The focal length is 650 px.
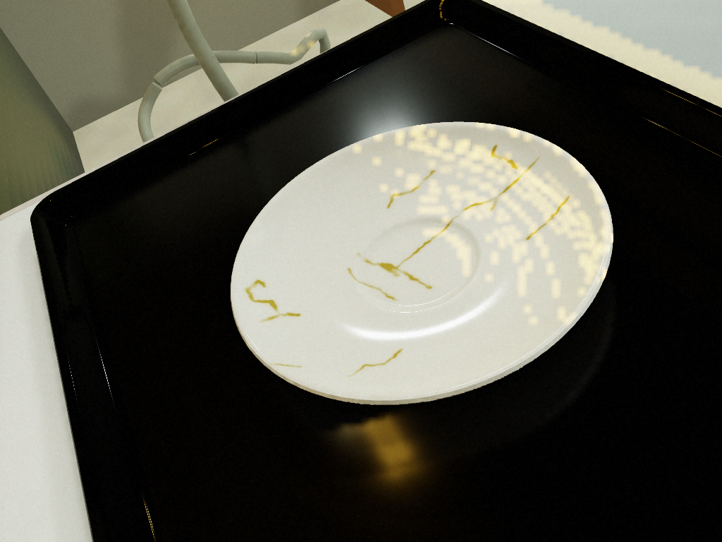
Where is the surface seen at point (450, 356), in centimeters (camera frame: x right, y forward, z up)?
(3.2, 23.3, -3.1)

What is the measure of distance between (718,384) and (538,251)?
0.079 m

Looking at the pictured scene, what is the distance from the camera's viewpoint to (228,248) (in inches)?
12.87

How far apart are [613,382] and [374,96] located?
23.2cm

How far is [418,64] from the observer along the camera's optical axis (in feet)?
1.312

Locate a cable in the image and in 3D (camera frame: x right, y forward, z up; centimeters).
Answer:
(224, 91), at (-9.5, 45.3, 12.5)

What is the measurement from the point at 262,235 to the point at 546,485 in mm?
161

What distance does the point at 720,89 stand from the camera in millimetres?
314

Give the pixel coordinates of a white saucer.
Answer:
(437,268)

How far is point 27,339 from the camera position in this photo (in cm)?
32.4

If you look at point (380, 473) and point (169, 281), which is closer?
point (380, 473)

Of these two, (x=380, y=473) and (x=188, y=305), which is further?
(x=188, y=305)

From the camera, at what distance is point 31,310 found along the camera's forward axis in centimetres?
34.0

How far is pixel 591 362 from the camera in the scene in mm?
230

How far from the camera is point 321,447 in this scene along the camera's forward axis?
9.26 inches

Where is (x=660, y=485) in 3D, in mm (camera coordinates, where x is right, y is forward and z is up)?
(90, 196, -64)

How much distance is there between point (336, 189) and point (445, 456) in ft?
0.472

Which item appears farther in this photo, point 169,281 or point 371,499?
point 169,281

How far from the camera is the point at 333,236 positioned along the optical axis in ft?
0.980
